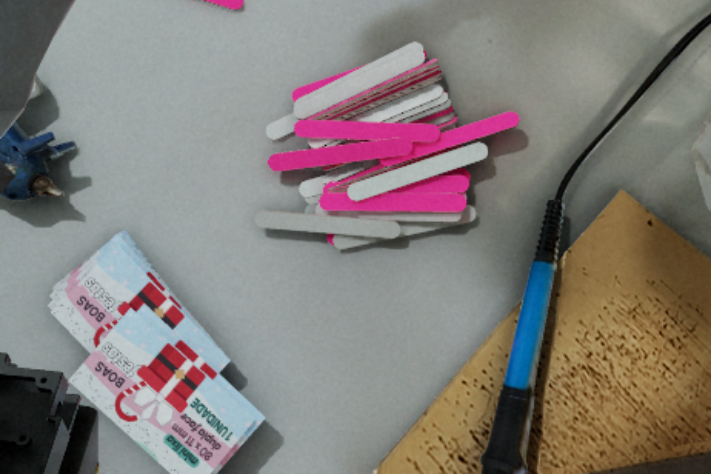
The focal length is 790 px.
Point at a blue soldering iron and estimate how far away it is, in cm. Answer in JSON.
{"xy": [500, 457], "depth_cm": 40.4}
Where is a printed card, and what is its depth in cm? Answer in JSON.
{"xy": [110, 290], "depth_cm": 43.1}
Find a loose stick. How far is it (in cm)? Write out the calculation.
Position in the image: (403, 60)
Endpoints: (294, 114), (423, 54)
Span in pixels = sqrt((423 - 294)**2 + (114 - 54)**2) = 142 px
True span ~ 8.1 cm
Depth = focal length * true span / span in pixels = 790 * 8.1 / 142 = 45.1 cm
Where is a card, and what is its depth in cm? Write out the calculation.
Position in the image: (143, 407)
Endpoints: (99, 344), (224, 455)
Span in pixels = sqrt((224 - 99)**2 + (455 - 344)**2) = 167 px
True span ~ 8.9 cm
Depth = focal length * true span / span in pixels = 790 * 8.9 / 167 = 42.1 cm
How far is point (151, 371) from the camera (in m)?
0.420
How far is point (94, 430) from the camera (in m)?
0.336
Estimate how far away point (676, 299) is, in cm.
43.1
